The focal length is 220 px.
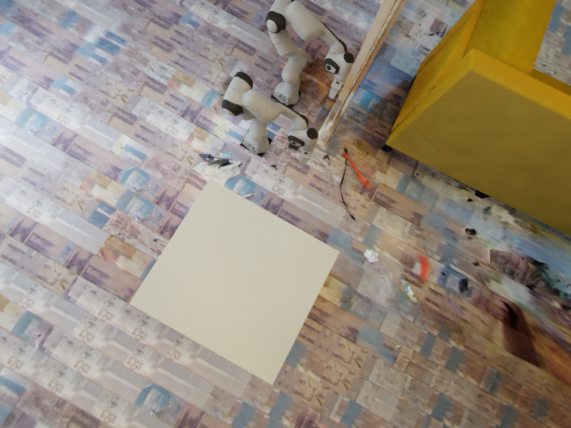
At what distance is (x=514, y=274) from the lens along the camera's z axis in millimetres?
1791

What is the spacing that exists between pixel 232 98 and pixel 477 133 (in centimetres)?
139.7

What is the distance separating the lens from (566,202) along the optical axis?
1.47 metres

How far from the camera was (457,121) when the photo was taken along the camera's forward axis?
1.28 meters

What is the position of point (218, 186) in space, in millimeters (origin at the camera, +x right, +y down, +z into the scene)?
(-283, -114, 937)

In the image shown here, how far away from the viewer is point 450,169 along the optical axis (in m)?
1.69

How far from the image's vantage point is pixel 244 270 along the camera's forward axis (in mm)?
898

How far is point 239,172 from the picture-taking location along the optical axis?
176.0 cm

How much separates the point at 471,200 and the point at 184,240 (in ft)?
7.27

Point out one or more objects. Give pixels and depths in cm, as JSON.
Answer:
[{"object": "cream-white square slab", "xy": [251, 273], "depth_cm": 89.9}, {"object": "white lattice partition", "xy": [381, 27], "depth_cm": 87.7}]

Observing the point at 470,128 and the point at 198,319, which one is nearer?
the point at 198,319

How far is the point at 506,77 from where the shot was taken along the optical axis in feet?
3.28

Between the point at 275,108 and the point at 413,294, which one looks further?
the point at 413,294

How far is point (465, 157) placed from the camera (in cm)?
151.4

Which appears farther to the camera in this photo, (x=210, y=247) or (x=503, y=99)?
(x=503, y=99)

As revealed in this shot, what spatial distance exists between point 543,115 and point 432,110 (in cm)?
45.7

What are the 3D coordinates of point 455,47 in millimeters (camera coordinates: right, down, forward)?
(995, -977, 1305)

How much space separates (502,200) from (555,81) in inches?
33.92
